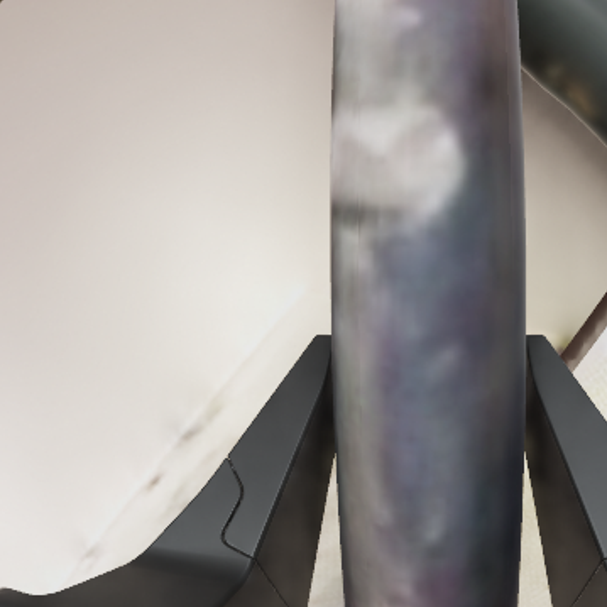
the spot at (16, 340) depth (from camera) (inches)	9
the mottled wooden bar at (450, 357) distance from viewpoint (inches)	4
the mottled wooden bar at (450, 357) to the spot at (572, 66) dist (inches)	5
viewer distance to the spot at (459, 119) (inches)	4
est. distance the spot at (350, 156) to the spot at (562, 565) (inches)	3
